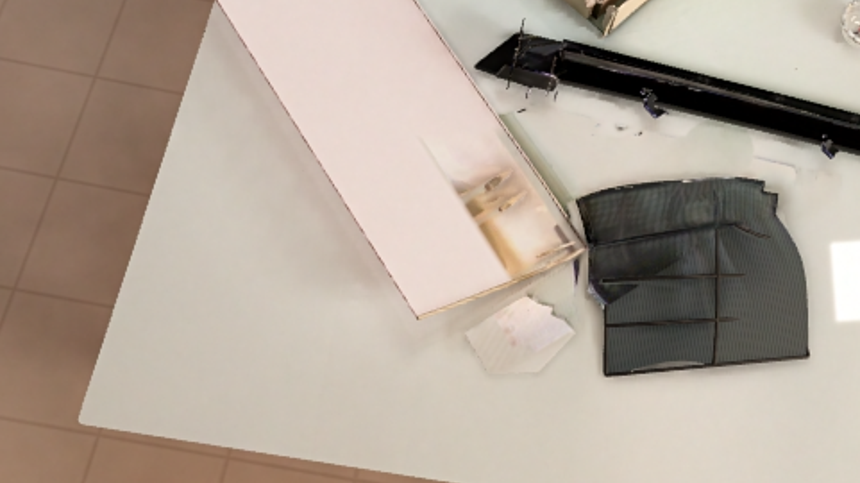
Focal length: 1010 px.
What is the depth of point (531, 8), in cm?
160.6
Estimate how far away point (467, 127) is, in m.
1.505
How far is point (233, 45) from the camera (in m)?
1.513
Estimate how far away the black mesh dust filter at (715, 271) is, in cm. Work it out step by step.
Physical span ≈ 31.8 cm
Edges: (588, 283), (802, 263)
Span in pixels = √((802 − 588)² + (283 − 263)²) = 215 px
Depth = focal length × physical span ÷ span in pixels = 1010 × 31.8 ÷ 215 = 149.4 cm
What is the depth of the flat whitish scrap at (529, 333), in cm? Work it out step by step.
Physical span ≈ 12.1 cm
Edges: (482, 362), (556, 318)
Span in pixels = √((556 − 482)² + (362 − 318)²) = 86 px
Depth = focal length × physical span ÷ span in pixels = 1010 × 12.1 ÷ 86 = 142.1 cm
